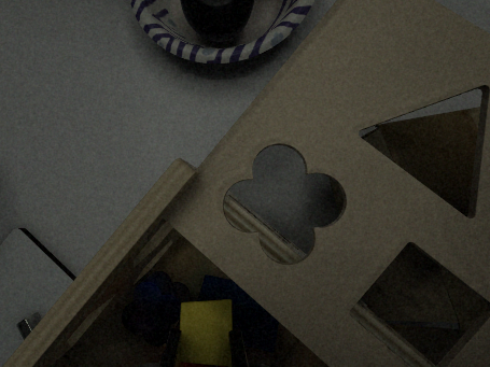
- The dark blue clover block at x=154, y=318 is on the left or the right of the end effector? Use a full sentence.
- The dark blue clover block at x=154, y=318 lies to the gripper's left.
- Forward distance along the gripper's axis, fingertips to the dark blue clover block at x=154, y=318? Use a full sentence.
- The dark blue clover block at x=154, y=318 lies ahead of the gripper tips, along the gripper axis, by 2.0 inches.
